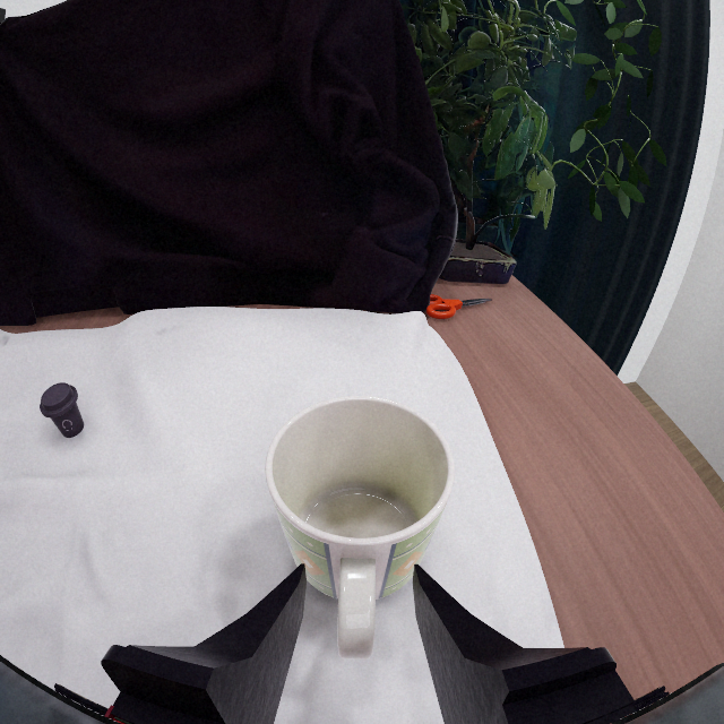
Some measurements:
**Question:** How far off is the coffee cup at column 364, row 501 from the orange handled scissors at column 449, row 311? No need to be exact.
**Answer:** ~29 centimetres

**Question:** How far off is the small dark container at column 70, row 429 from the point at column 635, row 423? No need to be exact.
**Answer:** ~53 centimetres

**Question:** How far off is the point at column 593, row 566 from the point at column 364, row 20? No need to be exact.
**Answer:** ~55 centimetres

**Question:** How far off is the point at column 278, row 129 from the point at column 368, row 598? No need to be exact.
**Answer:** ~43 centimetres

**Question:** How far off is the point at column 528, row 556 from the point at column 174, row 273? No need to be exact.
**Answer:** ~45 centimetres

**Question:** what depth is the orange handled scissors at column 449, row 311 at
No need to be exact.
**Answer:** ~44 centimetres

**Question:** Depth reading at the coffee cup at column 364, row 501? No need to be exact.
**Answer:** ~21 centimetres

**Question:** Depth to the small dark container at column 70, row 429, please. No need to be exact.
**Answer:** ~23 centimetres

